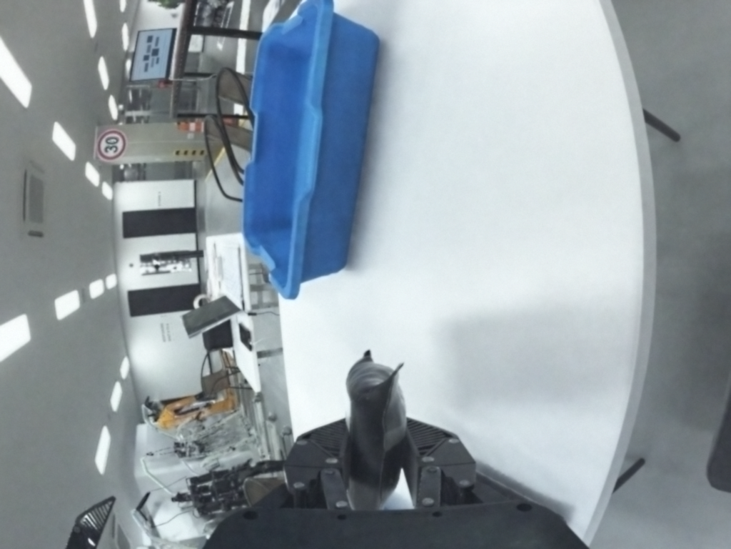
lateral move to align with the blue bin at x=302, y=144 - left by 10 cm
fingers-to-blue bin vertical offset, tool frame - up by 31 cm
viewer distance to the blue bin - 49 cm
